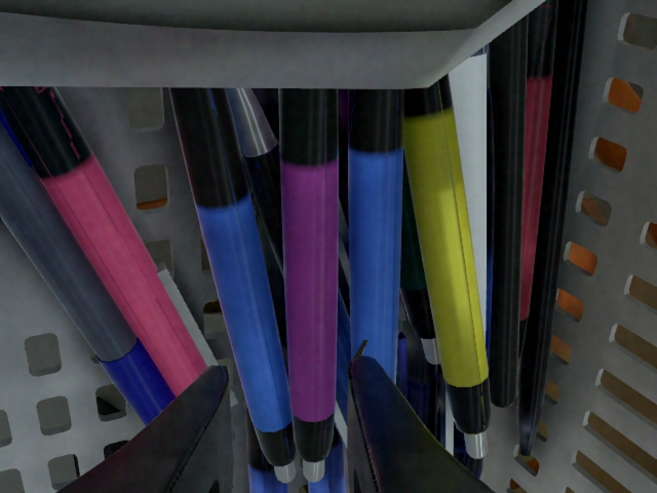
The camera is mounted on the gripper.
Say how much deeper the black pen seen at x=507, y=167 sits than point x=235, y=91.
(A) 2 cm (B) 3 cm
(B) 3 cm
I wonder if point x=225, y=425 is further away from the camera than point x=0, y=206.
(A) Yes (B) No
(B) No
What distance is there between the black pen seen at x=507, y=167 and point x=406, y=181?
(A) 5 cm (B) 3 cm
(B) 3 cm
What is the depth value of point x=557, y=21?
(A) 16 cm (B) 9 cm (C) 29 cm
(A) 16 cm
